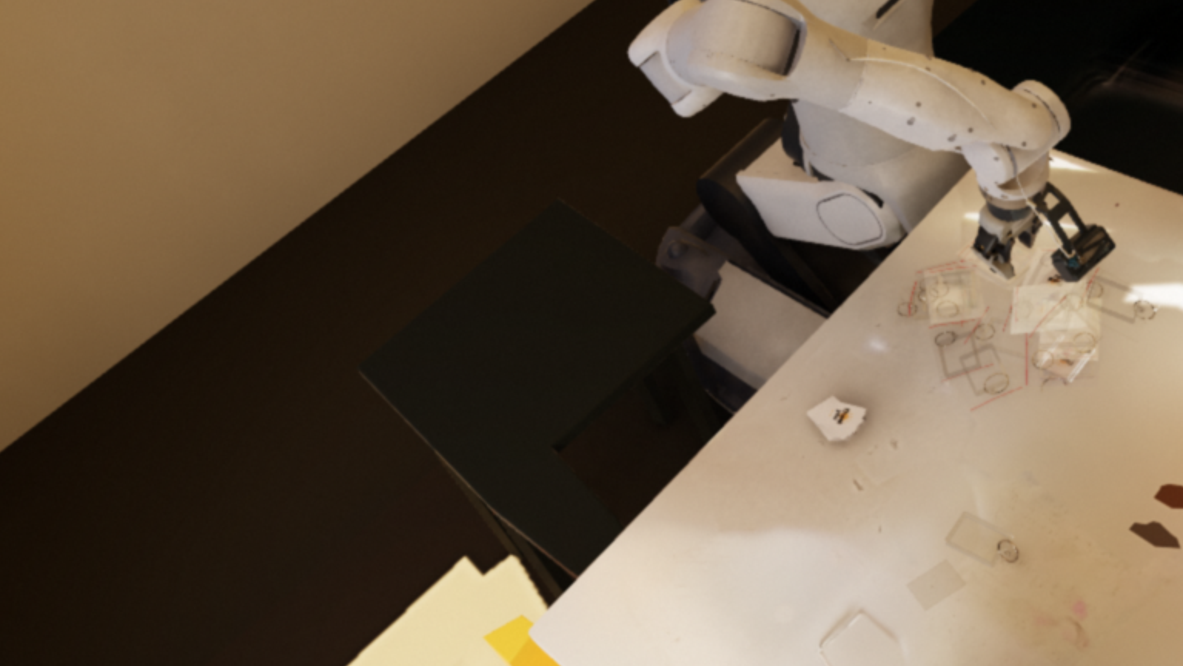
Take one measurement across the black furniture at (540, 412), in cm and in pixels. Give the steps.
True size ≈ 45.8 cm
Opposite edges: (457, 482), (688, 288)
Size in pixels = √((688 - 457)² + (482 - 288)²) = 302 px
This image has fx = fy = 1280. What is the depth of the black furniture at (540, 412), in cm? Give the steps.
Depth = focal length · true size / size in pixels = 1280 · 45.8 / 302 = 194.1 cm
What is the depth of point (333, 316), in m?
3.116
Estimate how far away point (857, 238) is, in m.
2.024
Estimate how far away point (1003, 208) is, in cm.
147.4
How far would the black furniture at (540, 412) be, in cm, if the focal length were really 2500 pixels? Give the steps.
Depth = focal length · true size / size in pixels = 2500 · 45.8 / 302 = 379.1 cm
